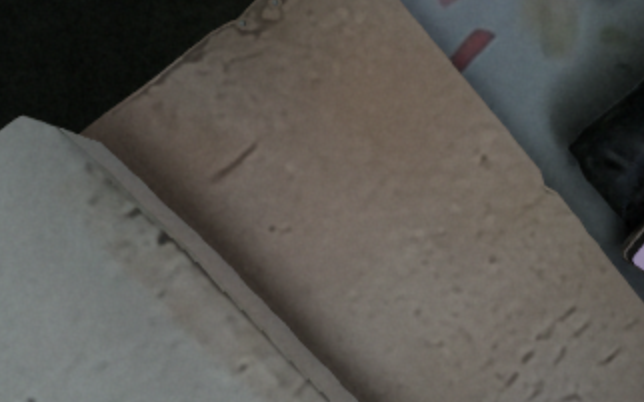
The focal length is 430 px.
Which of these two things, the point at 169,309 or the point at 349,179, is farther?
the point at 349,179

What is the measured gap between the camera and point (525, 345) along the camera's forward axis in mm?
158

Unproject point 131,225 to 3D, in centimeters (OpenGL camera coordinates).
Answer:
(-6.0, -0.8, -15.5)

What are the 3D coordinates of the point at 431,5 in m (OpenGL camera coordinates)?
(0.052, 0.091, -0.199)

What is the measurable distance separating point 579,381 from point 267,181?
14.8 cm

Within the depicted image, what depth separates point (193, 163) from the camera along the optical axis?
0.591 feet

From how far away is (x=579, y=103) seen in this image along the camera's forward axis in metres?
0.187

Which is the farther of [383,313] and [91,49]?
[91,49]

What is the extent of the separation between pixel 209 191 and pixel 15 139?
0.196 ft

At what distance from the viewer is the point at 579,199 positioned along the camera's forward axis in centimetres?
18.2

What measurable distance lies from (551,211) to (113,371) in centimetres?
16.7

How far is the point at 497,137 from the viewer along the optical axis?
168 mm

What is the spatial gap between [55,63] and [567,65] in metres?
0.989

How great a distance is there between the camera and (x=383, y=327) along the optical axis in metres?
0.165

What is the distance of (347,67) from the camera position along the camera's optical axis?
0.582 ft

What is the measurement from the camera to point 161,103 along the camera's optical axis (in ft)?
0.604

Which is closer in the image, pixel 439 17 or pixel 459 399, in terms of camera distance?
pixel 459 399
